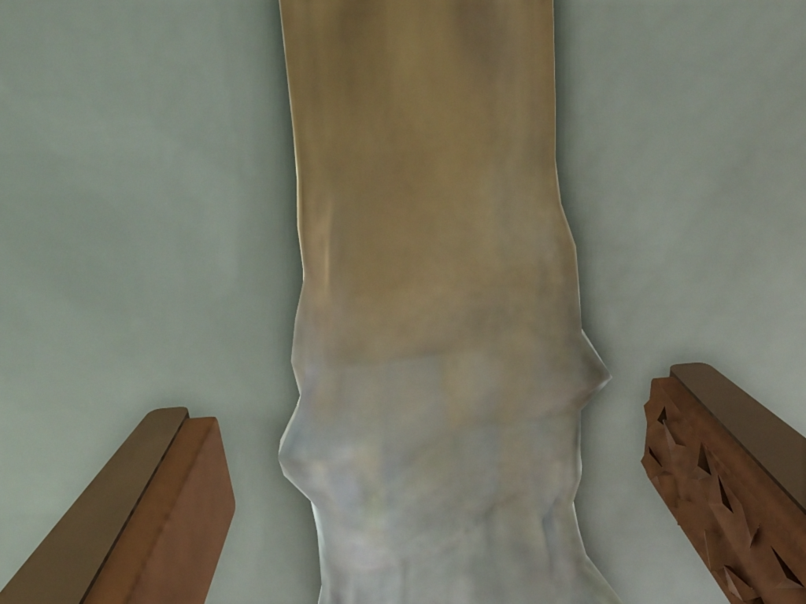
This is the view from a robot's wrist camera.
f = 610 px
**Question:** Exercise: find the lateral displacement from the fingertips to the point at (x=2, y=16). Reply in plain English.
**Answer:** The side offset from the fingertips to the point at (x=2, y=16) works out to 2 inches to the left.

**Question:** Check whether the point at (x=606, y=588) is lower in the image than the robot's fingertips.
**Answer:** Yes.

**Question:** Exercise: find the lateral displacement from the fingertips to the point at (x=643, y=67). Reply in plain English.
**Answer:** The side offset from the fingertips to the point at (x=643, y=67) works out to 1 inch to the right.

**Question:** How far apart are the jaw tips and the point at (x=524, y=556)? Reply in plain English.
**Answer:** The gap between the jaw tips and the point at (x=524, y=556) is about 1 inch.

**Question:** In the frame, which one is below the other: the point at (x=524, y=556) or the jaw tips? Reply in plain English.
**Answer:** In the frame, the point at (x=524, y=556) is below the jaw tips.

